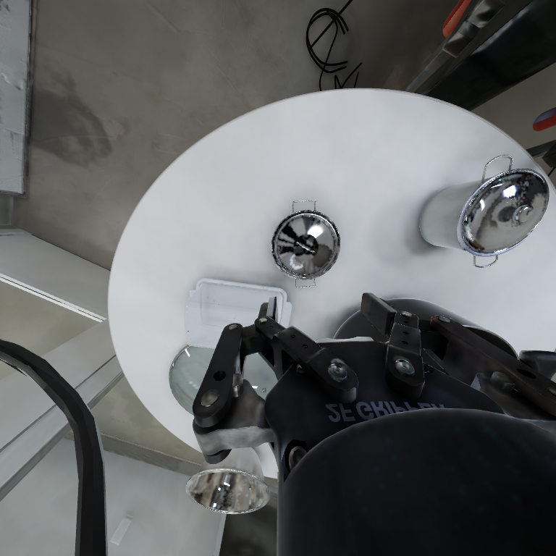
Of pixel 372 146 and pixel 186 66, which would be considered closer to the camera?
pixel 372 146

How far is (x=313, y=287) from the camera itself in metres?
0.309

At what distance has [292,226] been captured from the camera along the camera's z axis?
0.783 ft

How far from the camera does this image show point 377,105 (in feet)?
0.732

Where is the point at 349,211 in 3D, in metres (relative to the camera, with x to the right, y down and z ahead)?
(0.111, -0.103, 0.266)

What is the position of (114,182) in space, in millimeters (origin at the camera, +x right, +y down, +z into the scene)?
(-870, -507, 907)

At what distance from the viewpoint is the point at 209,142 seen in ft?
0.787

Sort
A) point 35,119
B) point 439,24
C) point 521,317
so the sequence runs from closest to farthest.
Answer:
point 521,317 < point 439,24 < point 35,119

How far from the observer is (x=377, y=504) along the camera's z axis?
1.05 inches

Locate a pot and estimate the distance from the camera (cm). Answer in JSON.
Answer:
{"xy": [439, 232], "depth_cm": 23.7}

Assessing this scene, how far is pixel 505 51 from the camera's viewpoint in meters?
0.244

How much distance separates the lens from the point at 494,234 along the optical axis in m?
0.201

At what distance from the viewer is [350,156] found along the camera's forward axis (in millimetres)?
242

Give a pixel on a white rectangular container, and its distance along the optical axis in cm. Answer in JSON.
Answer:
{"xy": [287, 308], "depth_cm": 29.9}

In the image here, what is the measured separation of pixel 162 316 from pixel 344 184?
0.398 m

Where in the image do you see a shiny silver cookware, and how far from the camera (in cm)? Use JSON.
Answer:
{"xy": [494, 211], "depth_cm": 19.2}

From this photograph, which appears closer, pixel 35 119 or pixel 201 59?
pixel 201 59

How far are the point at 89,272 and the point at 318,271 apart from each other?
4.411 ft

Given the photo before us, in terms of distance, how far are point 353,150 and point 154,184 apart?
29.7cm

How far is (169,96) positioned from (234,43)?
0.363 m

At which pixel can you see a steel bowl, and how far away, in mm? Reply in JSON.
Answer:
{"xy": [224, 487], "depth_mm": 460}
